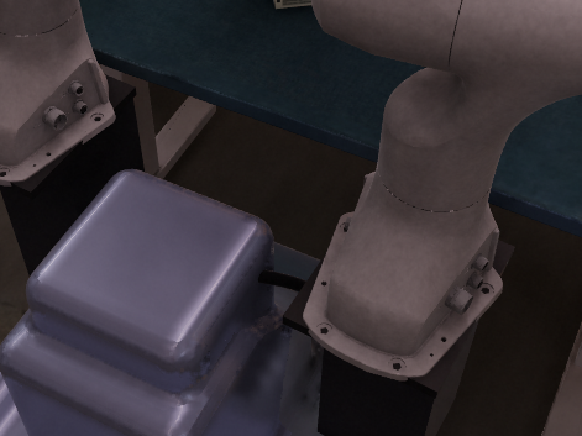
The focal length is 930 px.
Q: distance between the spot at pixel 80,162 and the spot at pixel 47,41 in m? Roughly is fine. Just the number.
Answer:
0.18
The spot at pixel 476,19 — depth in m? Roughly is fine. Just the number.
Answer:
0.70
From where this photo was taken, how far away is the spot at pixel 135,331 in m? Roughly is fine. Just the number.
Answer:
0.92
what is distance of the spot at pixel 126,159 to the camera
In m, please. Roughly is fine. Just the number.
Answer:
1.25
